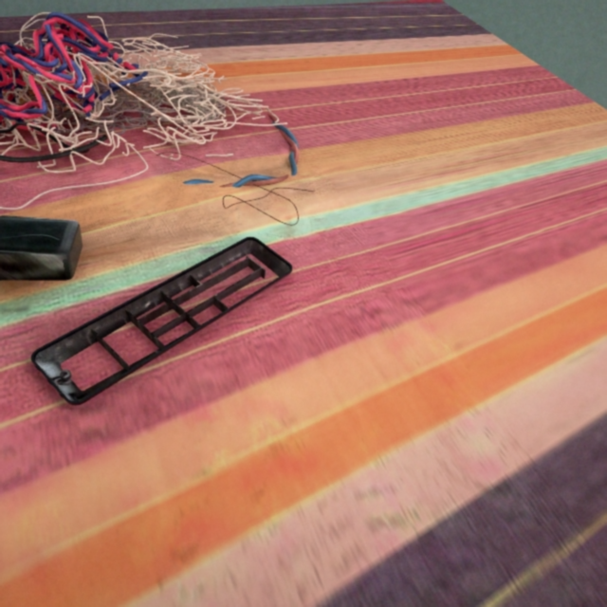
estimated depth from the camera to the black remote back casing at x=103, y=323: 34 cm
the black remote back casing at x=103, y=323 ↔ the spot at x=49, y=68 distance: 24 cm
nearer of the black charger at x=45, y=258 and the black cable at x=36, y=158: The black charger
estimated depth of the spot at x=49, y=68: 44 cm
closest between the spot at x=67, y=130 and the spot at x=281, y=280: The spot at x=281, y=280
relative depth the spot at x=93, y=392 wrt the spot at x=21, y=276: -5 cm
